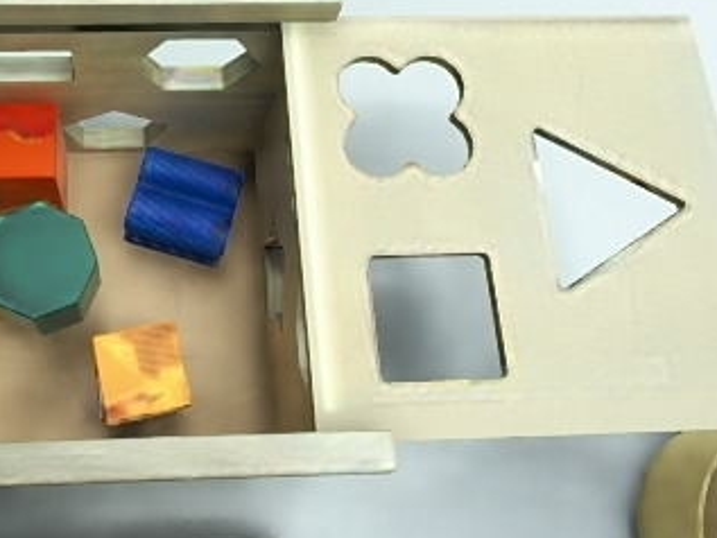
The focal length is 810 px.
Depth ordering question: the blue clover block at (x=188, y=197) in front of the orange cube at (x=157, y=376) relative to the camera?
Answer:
no
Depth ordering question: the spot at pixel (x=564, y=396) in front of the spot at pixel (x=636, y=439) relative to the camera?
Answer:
yes
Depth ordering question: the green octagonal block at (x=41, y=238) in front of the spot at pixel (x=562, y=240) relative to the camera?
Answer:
yes
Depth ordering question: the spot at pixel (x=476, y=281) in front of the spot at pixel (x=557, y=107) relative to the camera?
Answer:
no
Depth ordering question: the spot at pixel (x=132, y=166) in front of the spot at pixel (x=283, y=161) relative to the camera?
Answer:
no
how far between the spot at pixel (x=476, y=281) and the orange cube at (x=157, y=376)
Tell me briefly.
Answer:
~169 mm
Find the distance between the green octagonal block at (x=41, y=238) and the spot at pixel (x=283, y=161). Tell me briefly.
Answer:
89 mm
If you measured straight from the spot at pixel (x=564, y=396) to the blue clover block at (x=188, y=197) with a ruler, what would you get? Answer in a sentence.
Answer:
I get 148 mm.
